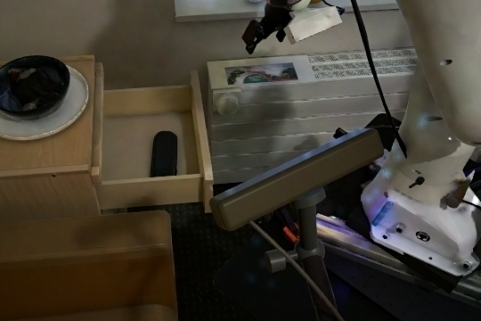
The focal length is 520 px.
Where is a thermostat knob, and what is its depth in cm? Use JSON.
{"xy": [224, 105], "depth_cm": 146.2}
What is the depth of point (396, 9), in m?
1.473
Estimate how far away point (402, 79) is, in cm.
151.5
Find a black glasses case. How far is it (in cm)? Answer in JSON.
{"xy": [164, 167], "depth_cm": 131.1}
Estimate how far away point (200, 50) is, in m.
1.524
